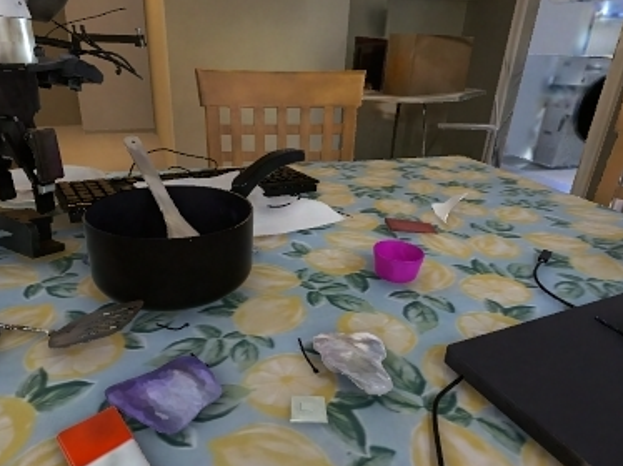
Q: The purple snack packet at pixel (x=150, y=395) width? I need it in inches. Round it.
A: 3
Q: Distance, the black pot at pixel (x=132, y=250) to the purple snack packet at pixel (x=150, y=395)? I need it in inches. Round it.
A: 5
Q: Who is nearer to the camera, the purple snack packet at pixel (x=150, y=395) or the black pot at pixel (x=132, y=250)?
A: purple snack packet
